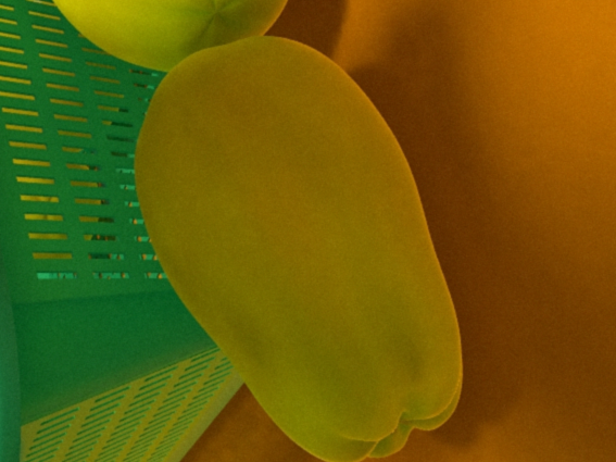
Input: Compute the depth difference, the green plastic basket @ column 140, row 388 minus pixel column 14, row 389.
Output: It's 6.2 cm farther away.
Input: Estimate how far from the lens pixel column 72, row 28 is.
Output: About 27.2 cm from the camera.
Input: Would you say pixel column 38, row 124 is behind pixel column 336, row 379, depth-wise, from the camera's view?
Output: yes
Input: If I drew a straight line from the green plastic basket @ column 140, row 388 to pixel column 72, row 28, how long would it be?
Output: My estimate is 11.7 cm.
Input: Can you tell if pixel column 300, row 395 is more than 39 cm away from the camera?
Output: no
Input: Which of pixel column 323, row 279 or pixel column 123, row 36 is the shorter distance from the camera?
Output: Pixel column 323, row 279, by the look of it.
